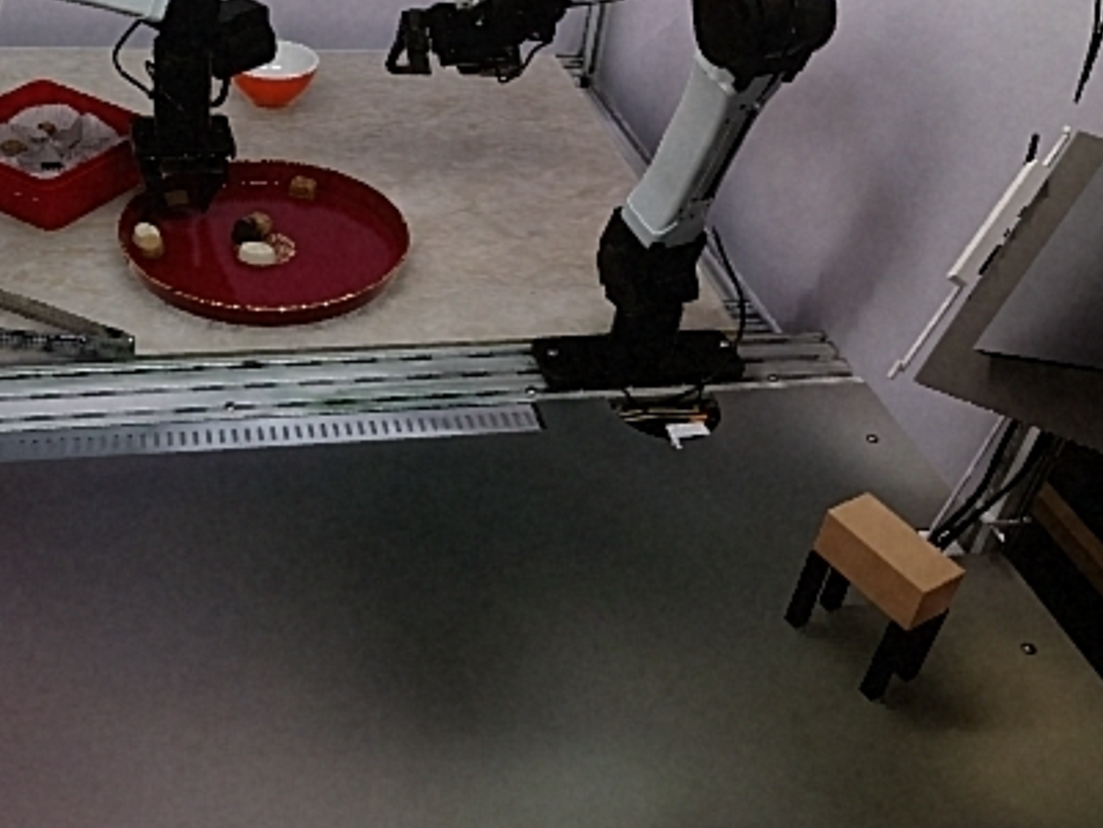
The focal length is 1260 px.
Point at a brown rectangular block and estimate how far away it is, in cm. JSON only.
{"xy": [906, 562], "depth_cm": 86.9}
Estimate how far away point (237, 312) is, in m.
1.199
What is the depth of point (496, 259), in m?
1.362
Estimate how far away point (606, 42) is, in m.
1.857
